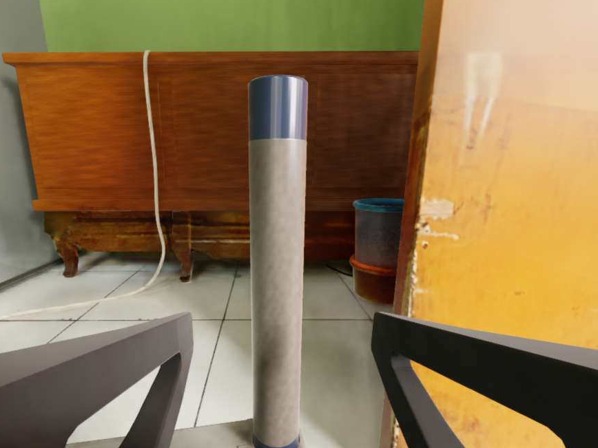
Measure the sideways offset of the surface at (297,444) from the jaws.
1.2 centimetres to the right, roughly.
how much further forward from the jaw tips to the grey pole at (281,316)
Around 2.6 centimetres forward.
Along the line the hand is pointing, how far ahead of the fingertips does the surface at (297,444) lie?
Estimated 3.3 centimetres.
